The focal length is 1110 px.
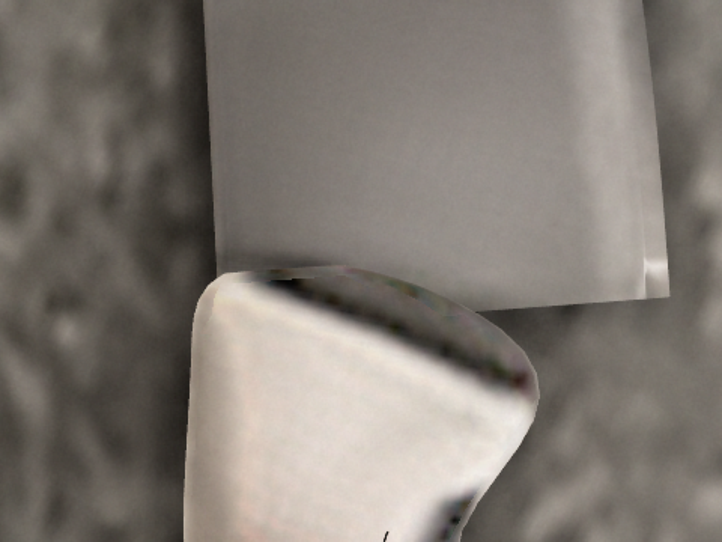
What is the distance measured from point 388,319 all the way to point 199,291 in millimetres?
29

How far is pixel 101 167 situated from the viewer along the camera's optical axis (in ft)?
0.43

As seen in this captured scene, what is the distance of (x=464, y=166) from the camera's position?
12.2 centimetres

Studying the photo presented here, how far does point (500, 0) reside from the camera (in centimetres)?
12.3

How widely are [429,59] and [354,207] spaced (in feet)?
0.06

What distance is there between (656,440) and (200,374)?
0.05 meters

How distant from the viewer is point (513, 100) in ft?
0.40

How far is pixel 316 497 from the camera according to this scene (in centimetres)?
11.1

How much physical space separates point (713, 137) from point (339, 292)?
0.157ft

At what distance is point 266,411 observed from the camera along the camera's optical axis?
11.2 centimetres

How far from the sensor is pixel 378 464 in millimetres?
112

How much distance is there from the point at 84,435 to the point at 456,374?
0.05 meters

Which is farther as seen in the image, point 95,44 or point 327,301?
point 95,44

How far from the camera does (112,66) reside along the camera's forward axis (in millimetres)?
132

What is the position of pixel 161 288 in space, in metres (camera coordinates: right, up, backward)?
(-0.024, -0.002, -0.132)

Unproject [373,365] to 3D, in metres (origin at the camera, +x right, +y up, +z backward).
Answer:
(0.001, -0.010, -0.113)

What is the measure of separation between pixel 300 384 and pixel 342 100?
3.1cm

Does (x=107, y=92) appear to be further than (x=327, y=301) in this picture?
Yes

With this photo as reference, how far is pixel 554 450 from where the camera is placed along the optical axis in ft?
0.42

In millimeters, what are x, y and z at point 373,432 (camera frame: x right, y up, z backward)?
(1, -16, -112)
